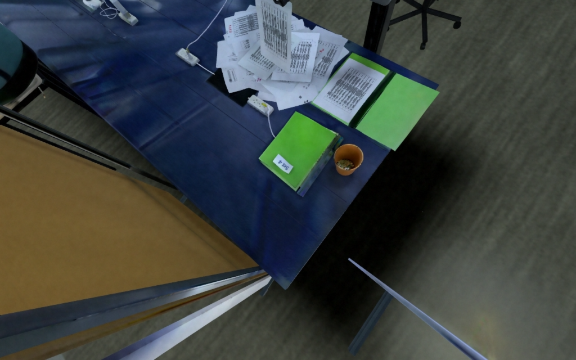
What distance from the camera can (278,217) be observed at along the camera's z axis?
3.463 feet

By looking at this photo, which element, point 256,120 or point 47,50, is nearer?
point 256,120

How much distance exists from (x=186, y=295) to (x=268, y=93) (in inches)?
41.65

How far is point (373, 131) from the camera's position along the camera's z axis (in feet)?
3.656

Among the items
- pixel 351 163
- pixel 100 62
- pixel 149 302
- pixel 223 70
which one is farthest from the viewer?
pixel 100 62

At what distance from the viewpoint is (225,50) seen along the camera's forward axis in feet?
4.547

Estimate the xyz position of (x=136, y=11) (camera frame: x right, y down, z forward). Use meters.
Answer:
(-1.020, -1.134, 1.593)

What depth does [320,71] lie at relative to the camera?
4.119ft

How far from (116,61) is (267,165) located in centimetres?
124.2

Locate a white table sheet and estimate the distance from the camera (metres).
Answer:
[271,43], 1.167 metres

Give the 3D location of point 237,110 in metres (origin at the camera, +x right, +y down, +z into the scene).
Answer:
(-0.269, -0.367, 1.252)

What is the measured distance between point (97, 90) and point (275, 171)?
4.104 feet

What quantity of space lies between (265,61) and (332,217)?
3.042 feet

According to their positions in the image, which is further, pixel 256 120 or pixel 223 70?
pixel 223 70

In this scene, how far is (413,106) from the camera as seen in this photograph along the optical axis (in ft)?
3.690

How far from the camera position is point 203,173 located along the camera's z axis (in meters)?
1.168

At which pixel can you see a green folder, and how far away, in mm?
(393,120), 1118 mm

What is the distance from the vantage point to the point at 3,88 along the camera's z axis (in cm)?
113.4

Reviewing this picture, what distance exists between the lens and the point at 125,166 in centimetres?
126.2
